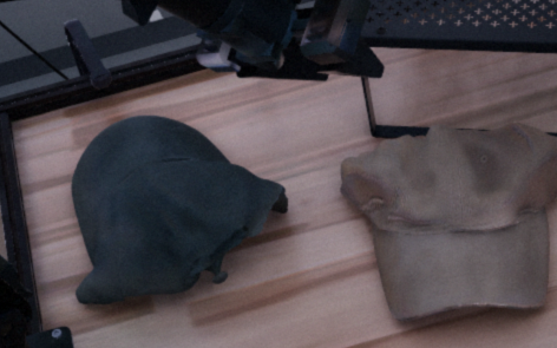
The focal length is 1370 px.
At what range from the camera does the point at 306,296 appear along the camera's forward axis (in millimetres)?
1203

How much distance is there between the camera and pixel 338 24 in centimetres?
103.2

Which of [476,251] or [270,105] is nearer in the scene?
[476,251]

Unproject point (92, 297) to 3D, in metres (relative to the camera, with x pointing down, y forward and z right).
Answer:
(0.111, 1.220, -0.166)

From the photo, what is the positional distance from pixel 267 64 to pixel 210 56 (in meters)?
0.07

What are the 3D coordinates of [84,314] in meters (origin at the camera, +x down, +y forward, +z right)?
(0.126, 1.227, -0.175)

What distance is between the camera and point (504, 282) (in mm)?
1135

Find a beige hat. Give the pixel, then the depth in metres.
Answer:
(483, 208), 1.166 metres

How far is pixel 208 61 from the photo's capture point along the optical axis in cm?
115.5

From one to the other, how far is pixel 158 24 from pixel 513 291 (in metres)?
1.72

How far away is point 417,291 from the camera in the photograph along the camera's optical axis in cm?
114.9

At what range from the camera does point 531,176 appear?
3.903 feet

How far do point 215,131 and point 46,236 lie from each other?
0.648ft

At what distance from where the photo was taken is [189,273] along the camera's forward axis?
118.8cm

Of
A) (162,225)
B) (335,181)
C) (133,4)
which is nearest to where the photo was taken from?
(133,4)

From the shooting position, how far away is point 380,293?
3.918 ft

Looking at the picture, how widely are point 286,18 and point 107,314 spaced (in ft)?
1.08

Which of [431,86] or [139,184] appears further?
[431,86]
